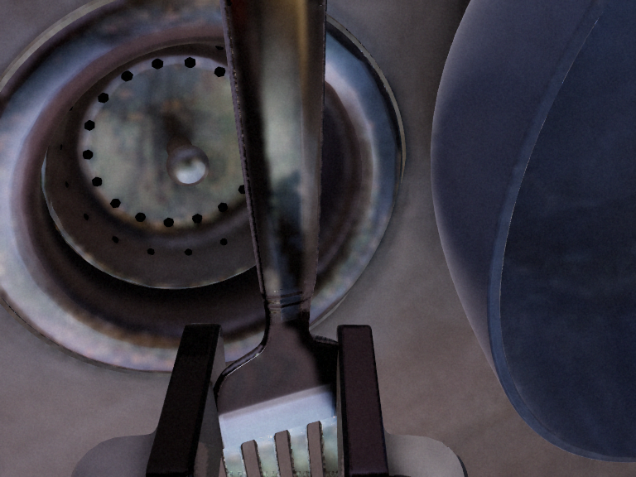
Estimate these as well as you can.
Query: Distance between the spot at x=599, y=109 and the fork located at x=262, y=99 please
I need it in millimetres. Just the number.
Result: 138
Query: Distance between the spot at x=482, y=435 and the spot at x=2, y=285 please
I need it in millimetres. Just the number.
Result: 179
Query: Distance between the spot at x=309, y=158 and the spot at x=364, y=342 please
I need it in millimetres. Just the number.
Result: 44
